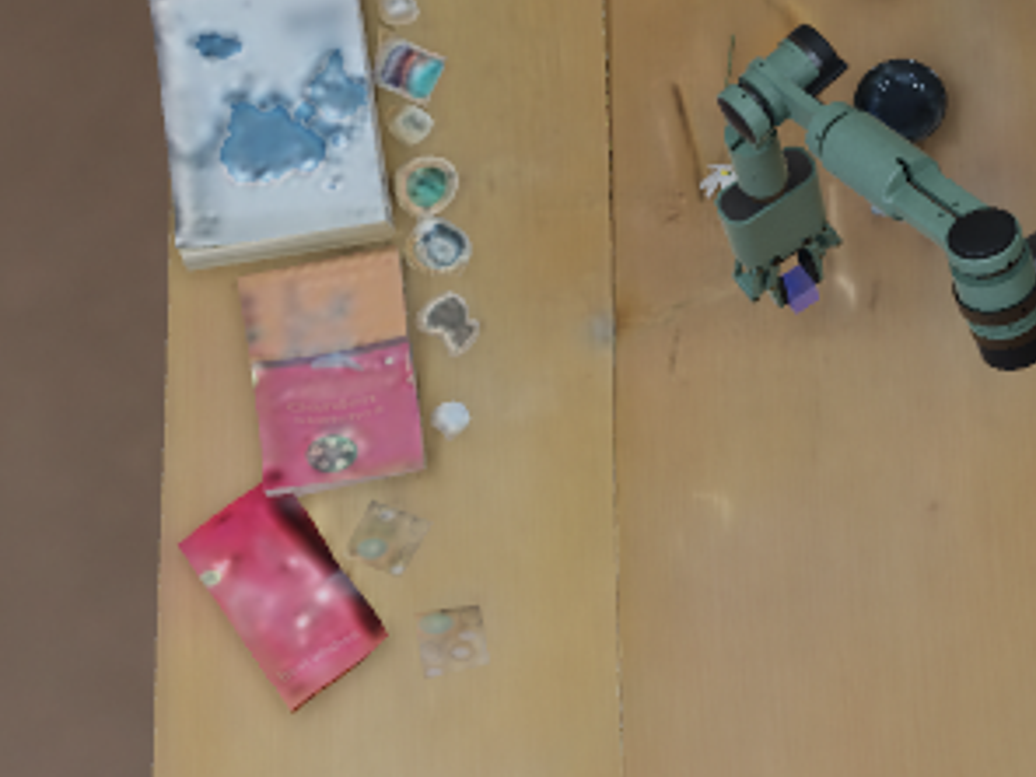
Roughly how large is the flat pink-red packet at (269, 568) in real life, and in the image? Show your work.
Physical size ≈ 20.7 cm
Edge pixels: (227, 506), (342, 676)
Apparent size = √((342 - 227)² + (676 - 506)²) = 205 px
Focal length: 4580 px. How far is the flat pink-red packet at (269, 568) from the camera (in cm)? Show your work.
Distance = focal length · physical size / apparent size = 4580 · 20.7 / 205 = 462.5 cm
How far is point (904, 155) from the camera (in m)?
3.89
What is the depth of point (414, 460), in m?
4.38
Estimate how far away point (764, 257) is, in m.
4.22
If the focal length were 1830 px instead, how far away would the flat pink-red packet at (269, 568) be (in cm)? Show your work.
Distance = focal length · physical size / apparent size = 1830 · 20.7 / 205 = 184.8 cm
